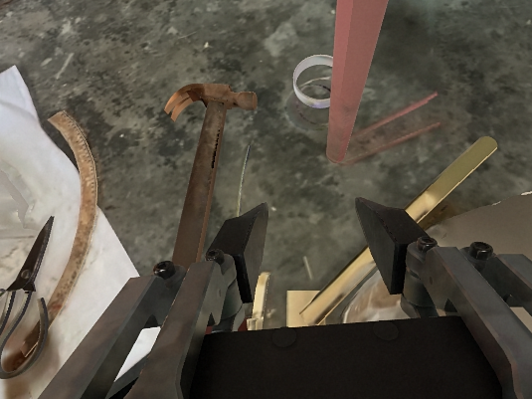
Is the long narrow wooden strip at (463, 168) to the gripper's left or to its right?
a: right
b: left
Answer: a
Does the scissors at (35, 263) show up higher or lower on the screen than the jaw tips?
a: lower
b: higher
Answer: a
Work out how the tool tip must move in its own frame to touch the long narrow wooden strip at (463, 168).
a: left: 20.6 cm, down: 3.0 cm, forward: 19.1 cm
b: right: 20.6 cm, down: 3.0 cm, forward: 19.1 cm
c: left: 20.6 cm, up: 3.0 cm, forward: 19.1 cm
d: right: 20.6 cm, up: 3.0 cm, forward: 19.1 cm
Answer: b
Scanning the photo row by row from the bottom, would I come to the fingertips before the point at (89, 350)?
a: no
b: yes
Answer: a
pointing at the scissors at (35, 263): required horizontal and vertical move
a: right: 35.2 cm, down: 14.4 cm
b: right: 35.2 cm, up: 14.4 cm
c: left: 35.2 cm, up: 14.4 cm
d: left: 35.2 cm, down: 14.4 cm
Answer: d
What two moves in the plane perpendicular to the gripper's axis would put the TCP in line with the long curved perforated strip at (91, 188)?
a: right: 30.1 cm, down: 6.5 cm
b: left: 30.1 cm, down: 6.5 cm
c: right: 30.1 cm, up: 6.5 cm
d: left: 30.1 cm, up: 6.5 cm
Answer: b
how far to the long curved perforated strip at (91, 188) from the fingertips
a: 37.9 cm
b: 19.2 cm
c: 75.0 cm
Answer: a
